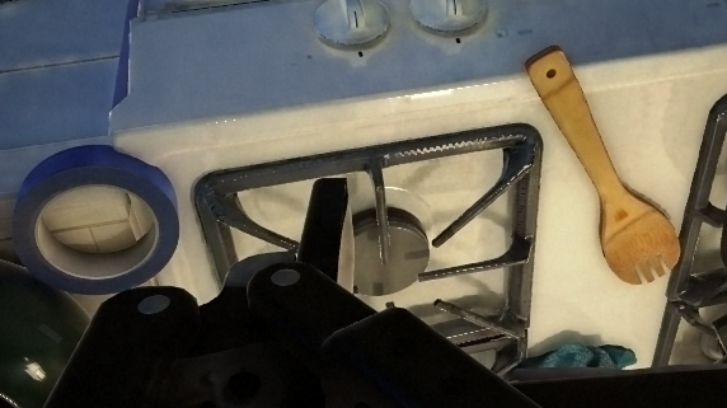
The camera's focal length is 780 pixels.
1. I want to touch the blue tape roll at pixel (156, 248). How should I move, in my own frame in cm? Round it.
The move is 20 cm left, 20 cm down and 34 cm forward.
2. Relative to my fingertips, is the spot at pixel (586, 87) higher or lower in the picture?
The spot at pixel (586, 87) is higher in the picture.
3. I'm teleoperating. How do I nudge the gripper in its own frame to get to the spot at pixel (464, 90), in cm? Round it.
Using the gripper's own axes, the move from the fingertips to the spot at pixel (464, 90) is 2 cm right, 9 cm down and 38 cm forward.
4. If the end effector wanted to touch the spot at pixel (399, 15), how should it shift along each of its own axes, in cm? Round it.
The hand-frame displacement from the fingertips to the spot at pixel (399, 15) is 2 cm left, 6 cm down and 45 cm forward.
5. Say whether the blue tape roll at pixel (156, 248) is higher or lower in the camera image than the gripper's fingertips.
The blue tape roll at pixel (156, 248) is lower in the camera image.
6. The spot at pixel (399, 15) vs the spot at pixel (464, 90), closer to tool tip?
The closer one is the spot at pixel (464, 90).
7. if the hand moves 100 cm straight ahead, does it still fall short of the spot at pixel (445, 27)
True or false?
False
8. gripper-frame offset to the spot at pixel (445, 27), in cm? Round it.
In the end effector's own frame, reaching the spot at pixel (445, 27) takes a move of 1 cm right, 6 cm down and 42 cm forward.
